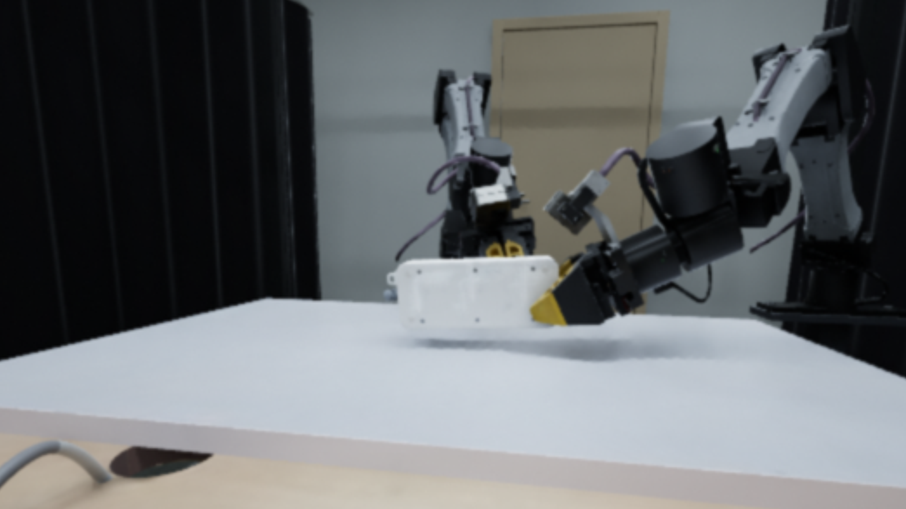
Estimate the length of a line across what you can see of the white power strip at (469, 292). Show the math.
True size ≈ 17.0 cm
Endpoints: (383, 294), (546, 291)
Size in the image = √((546 − 383)² + (294 − 291)²) = 163 px
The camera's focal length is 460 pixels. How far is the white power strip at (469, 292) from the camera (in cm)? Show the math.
Depth = focal length × true size / size in the image = 460 × 17.0 / 163 = 48.0 cm
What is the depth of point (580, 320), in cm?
43.3
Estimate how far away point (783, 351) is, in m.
0.498
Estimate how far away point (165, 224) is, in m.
1.568
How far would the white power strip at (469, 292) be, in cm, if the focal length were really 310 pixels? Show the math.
Depth = focal length × true size / size in the image = 310 × 17.0 / 163 = 32.3 cm
